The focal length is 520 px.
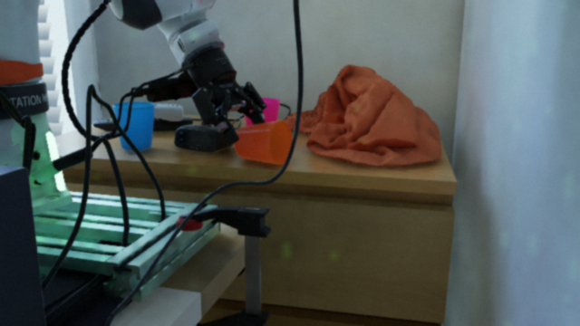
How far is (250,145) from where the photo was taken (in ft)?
2.917

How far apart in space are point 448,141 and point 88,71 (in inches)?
39.10

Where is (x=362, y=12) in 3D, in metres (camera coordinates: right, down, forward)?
(0.179, -0.370, 1.271)

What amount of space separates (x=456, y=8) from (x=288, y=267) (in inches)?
29.62

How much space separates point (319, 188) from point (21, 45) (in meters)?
0.501

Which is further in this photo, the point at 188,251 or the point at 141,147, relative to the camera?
the point at 141,147

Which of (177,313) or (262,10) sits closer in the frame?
(177,313)

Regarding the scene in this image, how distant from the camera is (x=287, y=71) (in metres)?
1.345

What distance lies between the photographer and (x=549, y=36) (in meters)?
0.541

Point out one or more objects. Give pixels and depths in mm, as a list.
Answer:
- thin black cable (121, 305): 437 mm
- white remote control (162, 113): 1136 mm
- orange towel (375, 115): 948 mm

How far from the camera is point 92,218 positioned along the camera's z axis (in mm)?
614

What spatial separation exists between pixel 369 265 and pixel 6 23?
623mm

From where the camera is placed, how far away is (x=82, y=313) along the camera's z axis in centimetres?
47.1

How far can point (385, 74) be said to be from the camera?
4.264ft

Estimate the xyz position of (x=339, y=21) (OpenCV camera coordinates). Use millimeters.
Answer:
(123, -352, 1287)

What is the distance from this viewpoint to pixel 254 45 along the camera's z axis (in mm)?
1344

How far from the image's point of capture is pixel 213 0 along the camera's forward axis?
2.862 feet
